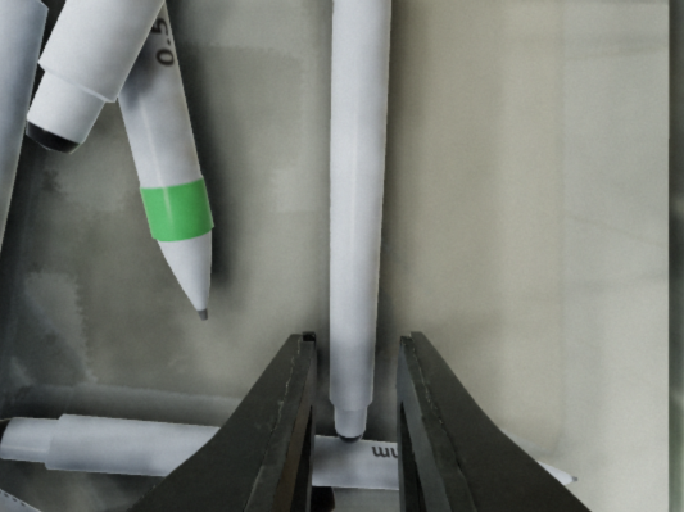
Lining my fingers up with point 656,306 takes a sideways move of 8.1 centimeters to the right.
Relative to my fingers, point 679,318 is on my right.
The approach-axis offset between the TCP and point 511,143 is 2.8 centimeters.
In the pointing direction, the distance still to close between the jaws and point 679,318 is 2.8 centimeters.
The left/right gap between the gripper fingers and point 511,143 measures 3.3 centimeters to the right.
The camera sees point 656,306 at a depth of 13.0 centimeters.
